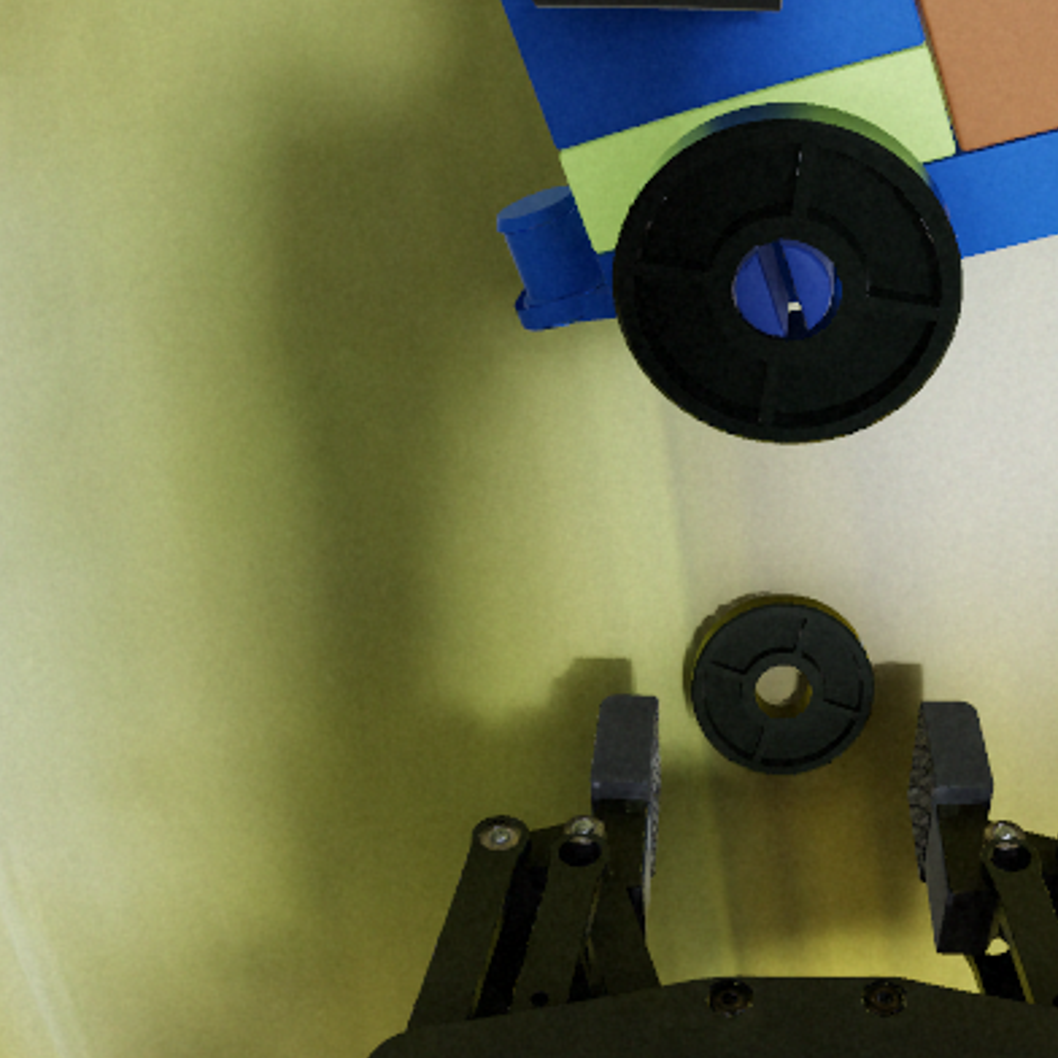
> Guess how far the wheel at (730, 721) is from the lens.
Its depth is about 19.5 cm.
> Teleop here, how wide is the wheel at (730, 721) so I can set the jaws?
Something like 2.7 cm.
